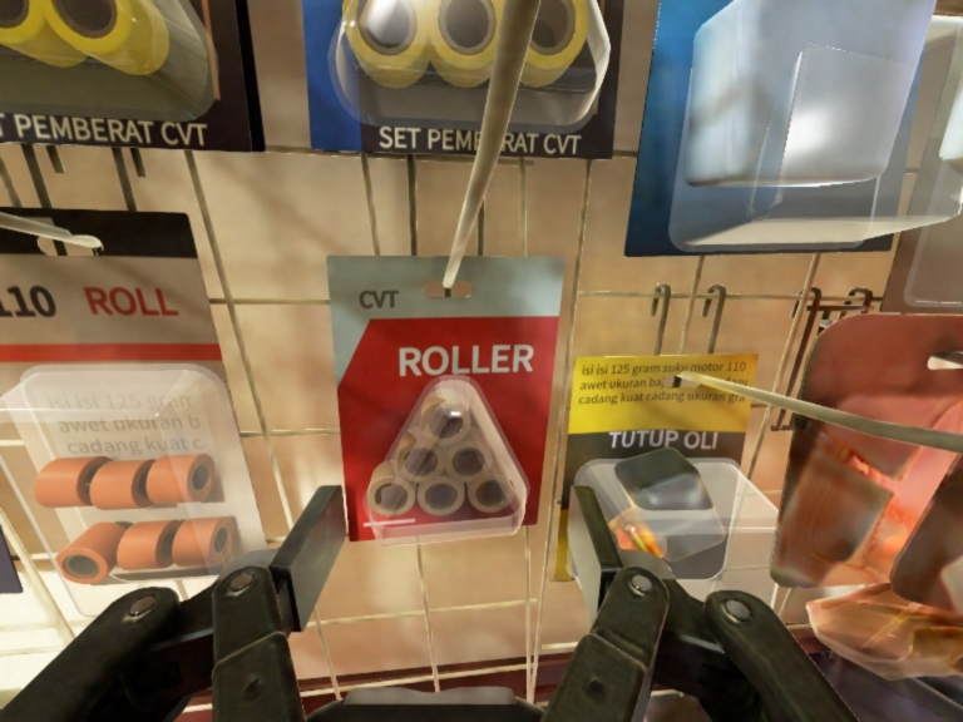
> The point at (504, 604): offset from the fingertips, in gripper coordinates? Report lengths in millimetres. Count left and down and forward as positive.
[-20, 81, 24]
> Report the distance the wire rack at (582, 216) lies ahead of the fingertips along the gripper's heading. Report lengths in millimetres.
16
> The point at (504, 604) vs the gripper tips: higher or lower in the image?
Lower.
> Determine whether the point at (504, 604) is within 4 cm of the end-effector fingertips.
No.
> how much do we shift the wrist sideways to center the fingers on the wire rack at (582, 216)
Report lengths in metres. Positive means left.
-0.043
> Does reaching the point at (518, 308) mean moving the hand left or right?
right
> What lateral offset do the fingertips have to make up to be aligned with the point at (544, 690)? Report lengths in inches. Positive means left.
-1.8
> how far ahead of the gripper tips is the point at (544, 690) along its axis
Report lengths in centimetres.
3.7
